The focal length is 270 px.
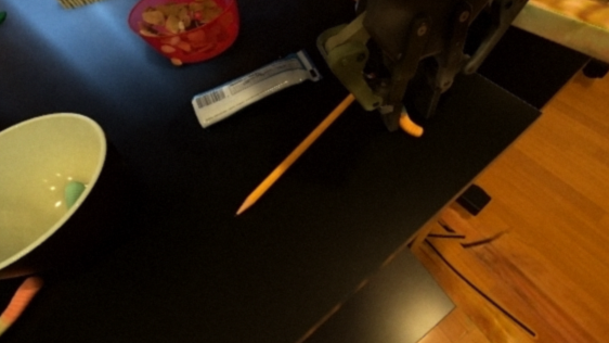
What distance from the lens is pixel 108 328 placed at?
203 millimetres

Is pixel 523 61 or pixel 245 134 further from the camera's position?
pixel 523 61

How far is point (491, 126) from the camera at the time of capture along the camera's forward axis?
0.682 feet

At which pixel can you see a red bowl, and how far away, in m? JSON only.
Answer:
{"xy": [193, 46], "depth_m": 0.299}

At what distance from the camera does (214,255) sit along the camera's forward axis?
21.0 cm

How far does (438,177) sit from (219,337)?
18.7 centimetres

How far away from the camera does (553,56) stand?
81.5 centimetres

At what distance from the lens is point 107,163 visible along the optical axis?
0.191m

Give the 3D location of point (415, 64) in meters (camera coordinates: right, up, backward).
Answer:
(0.072, 0.068, -0.156)

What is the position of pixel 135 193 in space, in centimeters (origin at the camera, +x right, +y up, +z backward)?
(-14.0, -1.8, -25.4)

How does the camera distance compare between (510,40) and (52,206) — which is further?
(510,40)

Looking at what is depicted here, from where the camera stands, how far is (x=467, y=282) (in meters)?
0.767

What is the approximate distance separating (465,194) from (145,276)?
843 mm

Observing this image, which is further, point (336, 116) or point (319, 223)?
point (336, 116)

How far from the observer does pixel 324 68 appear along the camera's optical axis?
283 millimetres

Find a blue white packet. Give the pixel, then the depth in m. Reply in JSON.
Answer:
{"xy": [274, 79], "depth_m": 0.267}

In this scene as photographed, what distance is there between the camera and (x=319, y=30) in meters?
0.318

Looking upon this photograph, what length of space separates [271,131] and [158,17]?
7.71 inches

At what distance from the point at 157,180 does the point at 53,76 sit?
0.246 metres
